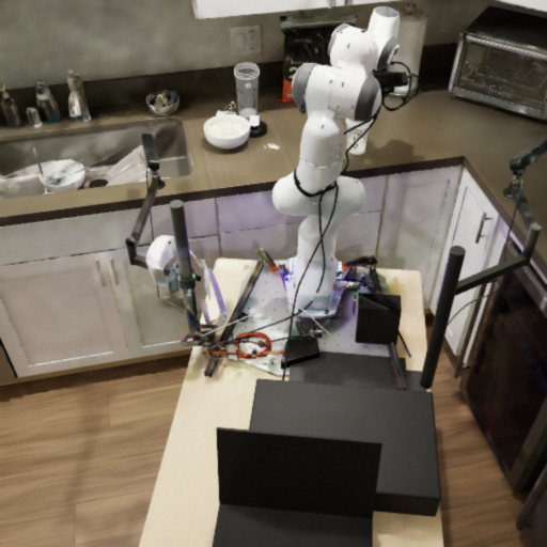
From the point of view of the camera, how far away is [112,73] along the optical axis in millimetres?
2516

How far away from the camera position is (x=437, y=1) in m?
2.598

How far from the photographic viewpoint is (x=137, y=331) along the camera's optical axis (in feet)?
8.533

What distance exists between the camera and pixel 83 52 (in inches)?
96.04

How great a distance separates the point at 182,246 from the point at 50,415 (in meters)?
1.327

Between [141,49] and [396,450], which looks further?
[141,49]

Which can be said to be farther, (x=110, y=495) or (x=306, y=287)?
(x=110, y=495)

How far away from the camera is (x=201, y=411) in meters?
1.769

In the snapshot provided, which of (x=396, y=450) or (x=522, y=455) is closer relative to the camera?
(x=396, y=450)

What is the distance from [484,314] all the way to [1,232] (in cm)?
169.3

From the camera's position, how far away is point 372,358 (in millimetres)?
1868

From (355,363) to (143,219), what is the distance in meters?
0.736

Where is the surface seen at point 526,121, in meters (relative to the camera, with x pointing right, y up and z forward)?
(0.956, 0.576, 2.488)

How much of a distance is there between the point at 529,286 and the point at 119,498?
1.607 meters

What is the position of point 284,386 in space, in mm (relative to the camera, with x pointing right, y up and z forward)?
(29, -295, 1719)

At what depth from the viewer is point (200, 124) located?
8.141 ft

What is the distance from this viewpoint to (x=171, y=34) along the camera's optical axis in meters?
2.463
